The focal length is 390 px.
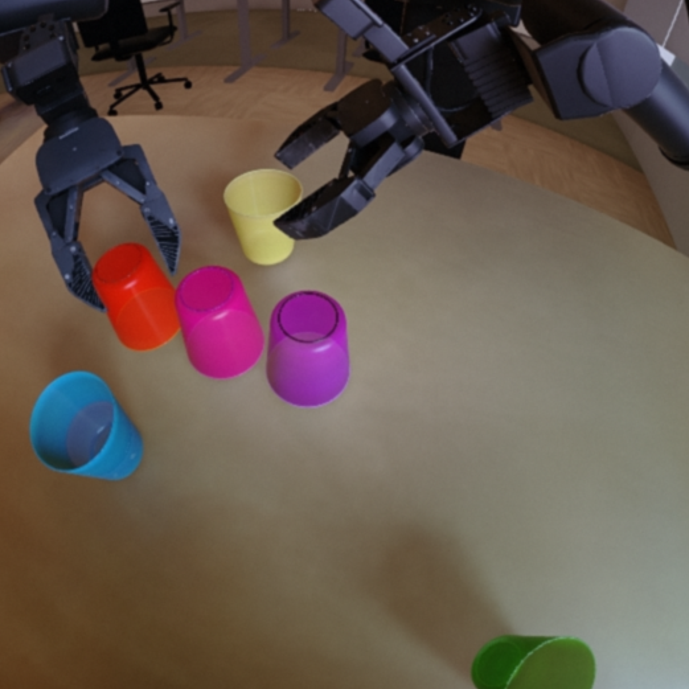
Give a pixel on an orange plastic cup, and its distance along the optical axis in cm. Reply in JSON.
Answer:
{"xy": [122, 278], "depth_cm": 27.4}

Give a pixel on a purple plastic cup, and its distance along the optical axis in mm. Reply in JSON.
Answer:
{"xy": [300, 345], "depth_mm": 271}

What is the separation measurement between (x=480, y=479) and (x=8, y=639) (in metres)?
0.475

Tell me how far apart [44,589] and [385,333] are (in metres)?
0.414

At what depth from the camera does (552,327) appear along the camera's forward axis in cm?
40.8

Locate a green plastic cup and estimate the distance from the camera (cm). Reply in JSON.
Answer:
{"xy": [507, 677], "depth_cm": 16.7}

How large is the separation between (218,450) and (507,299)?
34.6 cm

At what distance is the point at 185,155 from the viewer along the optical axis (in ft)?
1.705

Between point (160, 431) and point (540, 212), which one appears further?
point (540, 212)

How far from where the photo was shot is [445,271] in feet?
1.417

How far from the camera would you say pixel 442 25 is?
0.716ft

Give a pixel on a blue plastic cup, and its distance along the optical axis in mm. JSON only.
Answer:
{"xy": [95, 425], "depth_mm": 268}

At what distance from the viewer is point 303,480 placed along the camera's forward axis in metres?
0.304

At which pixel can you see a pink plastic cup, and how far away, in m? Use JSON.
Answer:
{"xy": [225, 303], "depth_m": 0.283}

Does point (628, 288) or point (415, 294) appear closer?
point (415, 294)

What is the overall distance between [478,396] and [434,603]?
0.194 m

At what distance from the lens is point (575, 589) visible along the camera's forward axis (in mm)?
264

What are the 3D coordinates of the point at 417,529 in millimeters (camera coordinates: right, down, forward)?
(61, 152, 290)

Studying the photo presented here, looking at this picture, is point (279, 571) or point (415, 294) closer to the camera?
point (279, 571)

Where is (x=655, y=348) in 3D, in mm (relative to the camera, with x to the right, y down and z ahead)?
(426, 5, 412)

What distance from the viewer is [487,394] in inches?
14.09

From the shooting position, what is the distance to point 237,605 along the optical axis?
0.246m
